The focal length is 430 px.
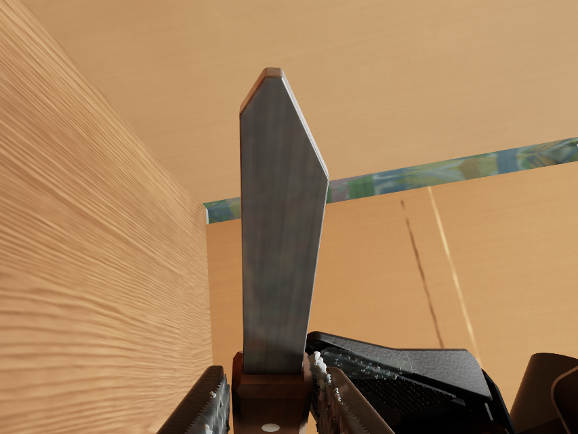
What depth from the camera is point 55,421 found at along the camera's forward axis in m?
0.337

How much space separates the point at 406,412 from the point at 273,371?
0.291 ft

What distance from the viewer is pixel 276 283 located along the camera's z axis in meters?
0.071

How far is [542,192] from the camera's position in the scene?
78.6 centimetres

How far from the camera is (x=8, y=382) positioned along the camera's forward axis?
0.296 m

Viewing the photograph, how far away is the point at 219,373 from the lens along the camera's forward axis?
0.086 m

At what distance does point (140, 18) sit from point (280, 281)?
17.00 inches

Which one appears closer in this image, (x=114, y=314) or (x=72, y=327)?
(x=72, y=327)

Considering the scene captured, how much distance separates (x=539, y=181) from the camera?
2.606 feet

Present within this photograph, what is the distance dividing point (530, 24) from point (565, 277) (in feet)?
1.413

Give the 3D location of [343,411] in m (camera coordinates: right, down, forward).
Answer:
(0.009, 0.032, 0.071)

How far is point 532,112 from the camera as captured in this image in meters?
0.680

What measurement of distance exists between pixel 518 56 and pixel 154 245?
532 millimetres

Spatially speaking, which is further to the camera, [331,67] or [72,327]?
[331,67]

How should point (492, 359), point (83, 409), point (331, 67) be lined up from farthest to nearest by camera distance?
point (492, 359), point (331, 67), point (83, 409)

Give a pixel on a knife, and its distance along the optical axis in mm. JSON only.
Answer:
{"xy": [274, 372], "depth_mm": 88}

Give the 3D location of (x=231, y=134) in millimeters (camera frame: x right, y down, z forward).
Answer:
(-85, -121, 627)

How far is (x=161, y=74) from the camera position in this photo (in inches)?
19.52
